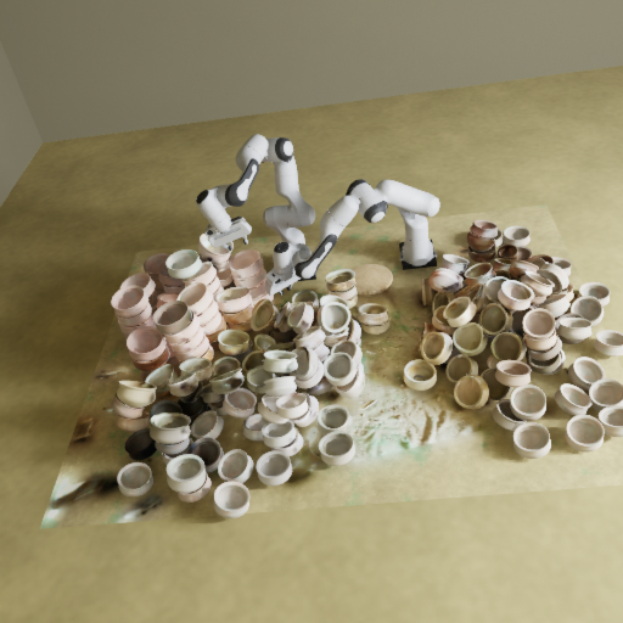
what is distance of the beige pot seen at column 432, row 344 to the camera
Round it.

approximately 3.0 m

narrower than 0.2 m, the clay pot seen at column 538, row 319? Return a boolean.

true

how far away is the clay pot seen at column 538, row 319 from the camera in this shot
Round it.

approximately 2.8 m

Give the depth of the small beige pot seen at column 371, row 310 relative to the camera. Round it.

approximately 3.3 m

